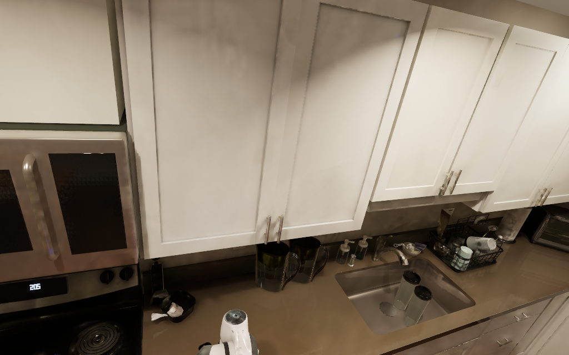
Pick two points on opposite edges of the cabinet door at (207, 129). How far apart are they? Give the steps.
Actual size ~ 44.9 cm
Endpoints: (133, 129), (283, 129)
Size in the image = 283 - 133 = 150 px
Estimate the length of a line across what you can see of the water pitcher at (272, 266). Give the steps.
Actual size ~ 23.6 cm
Endpoints: (255, 266), (300, 266)
Size in the image = 300 - 255 = 45 px
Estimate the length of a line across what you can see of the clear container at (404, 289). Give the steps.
Actual size ~ 26.1 cm
Endpoints: (396, 307), (414, 271)
Size in the image = sqrt((414 - 396)**2 + (307 - 271)**2) = 40 px
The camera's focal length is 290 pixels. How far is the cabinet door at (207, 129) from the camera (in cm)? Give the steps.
Depth = focal length * actual size / size in the image = 290 * 44.9 / 150 = 86.8 cm
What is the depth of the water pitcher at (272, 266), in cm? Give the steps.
Depth = focal length * actual size / size in the image = 290 * 23.6 / 45 = 152.1 cm
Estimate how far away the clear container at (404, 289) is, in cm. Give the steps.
Depth = focal length * actual size / size in the image = 290 * 26.1 / 40 = 189.2 cm
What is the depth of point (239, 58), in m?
0.838
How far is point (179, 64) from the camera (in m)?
0.790
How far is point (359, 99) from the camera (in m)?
1.050
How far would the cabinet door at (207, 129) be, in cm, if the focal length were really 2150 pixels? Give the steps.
Depth = focal length * actual size / size in the image = 2150 * 44.9 / 150 = 643.6 cm
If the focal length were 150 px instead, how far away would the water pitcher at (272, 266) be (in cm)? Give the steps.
Depth = focal length * actual size / size in the image = 150 * 23.6 / 45 = 78.7 cm
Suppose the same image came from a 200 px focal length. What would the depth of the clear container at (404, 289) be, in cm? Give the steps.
Depth = focal length * actual size / size in the image = 200 * 26.1 / 40 = 130.5 cm
